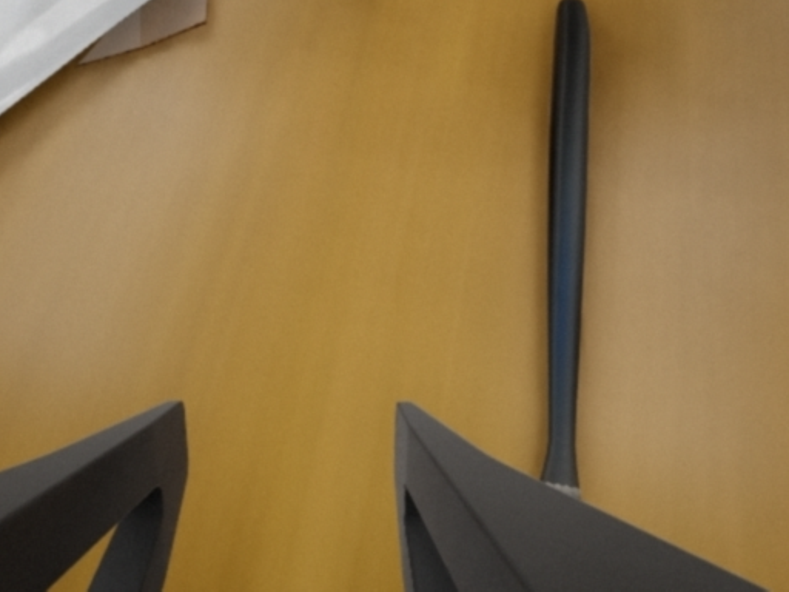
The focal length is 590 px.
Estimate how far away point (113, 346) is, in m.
0.166
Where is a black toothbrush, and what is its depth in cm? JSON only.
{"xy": [563, 77], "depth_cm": 18.6}
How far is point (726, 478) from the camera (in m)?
0.151
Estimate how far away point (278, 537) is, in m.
0.147
